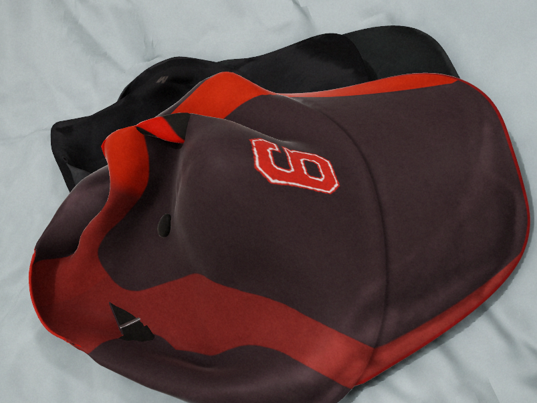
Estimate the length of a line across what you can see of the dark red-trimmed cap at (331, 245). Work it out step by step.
Physical span ≈ 28.6 cm
Edges: (36, 244), (525, 247)
Span in the image = √((525 - 36)² + (247 - 244)²) = 489 px
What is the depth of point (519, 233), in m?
0.305
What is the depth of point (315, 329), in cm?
28.7
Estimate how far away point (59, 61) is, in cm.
54.6
